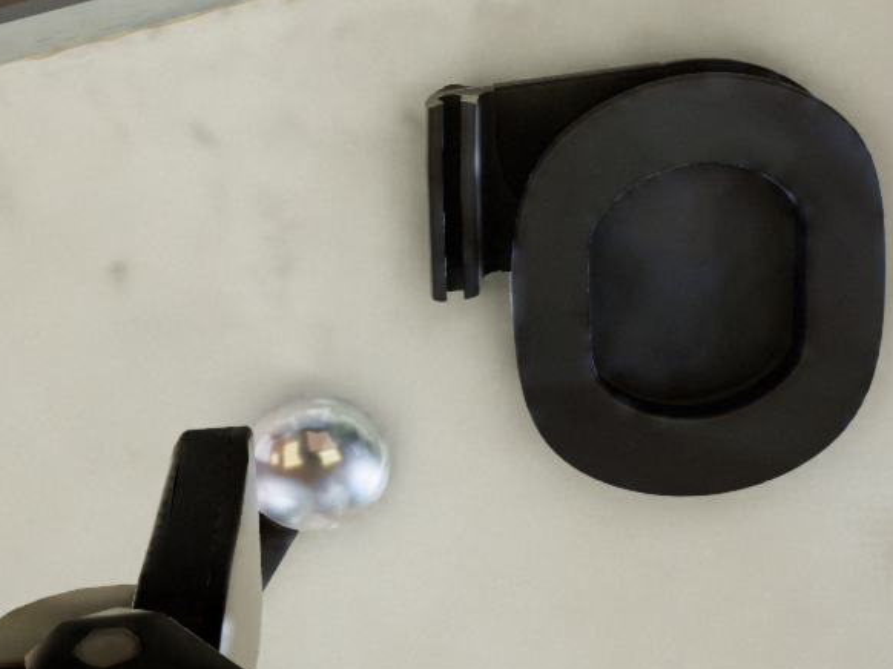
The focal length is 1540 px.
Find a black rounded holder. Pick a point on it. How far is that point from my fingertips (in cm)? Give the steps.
Where the fingertips would meet: pixel (644, 427), depth: about 16.7 cm
Black rounded holder: pixel (731, 313), depth: about 22.2 cm
Ahead = object depth - fingertip depth = 22.2 - 16.7 = 5.5 cm
Right of the fingertips: about 2.2 cm
Down from the fingertips: about -0.9 cm
Distance = sqrt(ahead^2 + right^2 + down^2) = sqrt(5.5^2 + 2.2^2 + (-0.9)^2) = 6.0 cm
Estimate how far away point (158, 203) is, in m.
0.22
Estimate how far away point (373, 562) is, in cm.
24.6
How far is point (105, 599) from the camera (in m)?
0.12
